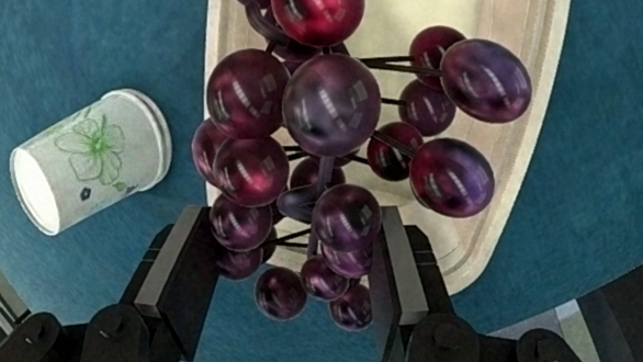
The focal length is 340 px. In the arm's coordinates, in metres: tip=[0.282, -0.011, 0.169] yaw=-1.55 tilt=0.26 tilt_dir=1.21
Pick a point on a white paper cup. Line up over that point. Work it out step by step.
White paper cup: pixel (63, 194)
Spot straight below the gripper: (351, 137)
Error right in the image ≈ -0.127 m
Error up in the image ≈ -0.008 m
Image right, in the arm's axes = (cos(yaw), sin(yaw)) = (cos(-1.55), sin(-1.55)) = (0.021, -1.000)
Image up, in the arm's axes = (-sin(yaw), cos(yaw)) = (1.000, 0.021)
Move = error right * image right + error up * image up = -0.127 * (0.021, -1.000) + (-0.008) * (1.000, 0.021) = (-0.011, 0.127) m
Goal = tip + move = (0.282, -0.011) + (-0.011, 0.127) = (0.271, 0.116) m
Distance to move = sqrt((-0.011)^2 + 0.127^2) = 0.127 m
Lined up before moving (within 0.02 m)? 0.127 >= 0.02, so no
